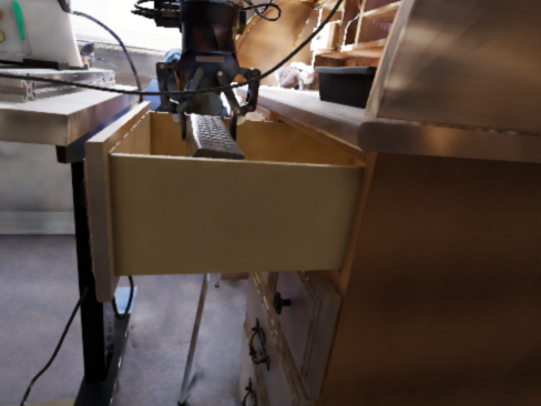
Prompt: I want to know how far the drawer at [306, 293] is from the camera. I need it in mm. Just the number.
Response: 402

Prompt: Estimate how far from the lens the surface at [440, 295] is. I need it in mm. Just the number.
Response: 394

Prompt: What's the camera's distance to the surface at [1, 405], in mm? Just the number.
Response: 770

